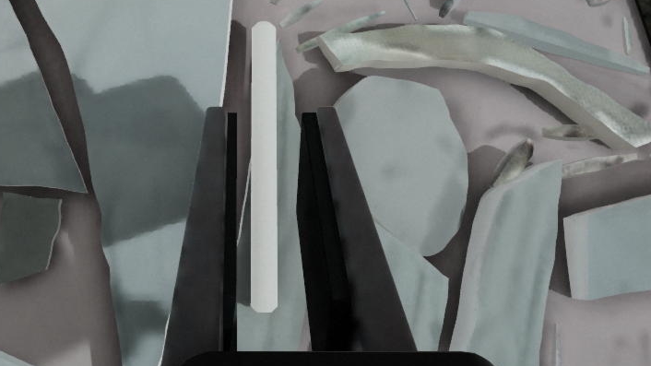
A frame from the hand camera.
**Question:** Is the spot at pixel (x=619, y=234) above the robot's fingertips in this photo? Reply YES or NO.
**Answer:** NO.

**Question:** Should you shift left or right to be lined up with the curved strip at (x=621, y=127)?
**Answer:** right

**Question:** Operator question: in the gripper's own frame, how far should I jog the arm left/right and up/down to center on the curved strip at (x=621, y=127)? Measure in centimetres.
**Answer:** 10.1 right, then 1.3 down

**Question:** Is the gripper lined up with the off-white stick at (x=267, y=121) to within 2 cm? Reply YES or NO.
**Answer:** YES.

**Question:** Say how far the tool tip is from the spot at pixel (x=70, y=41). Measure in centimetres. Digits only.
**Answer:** 7.0

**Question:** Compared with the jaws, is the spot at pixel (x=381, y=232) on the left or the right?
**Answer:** right

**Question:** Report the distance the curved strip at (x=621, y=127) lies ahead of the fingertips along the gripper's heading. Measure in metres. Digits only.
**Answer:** 0.034

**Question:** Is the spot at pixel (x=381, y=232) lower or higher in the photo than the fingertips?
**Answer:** Lower.

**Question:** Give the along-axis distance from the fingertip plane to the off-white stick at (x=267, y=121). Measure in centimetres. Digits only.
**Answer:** 3.2

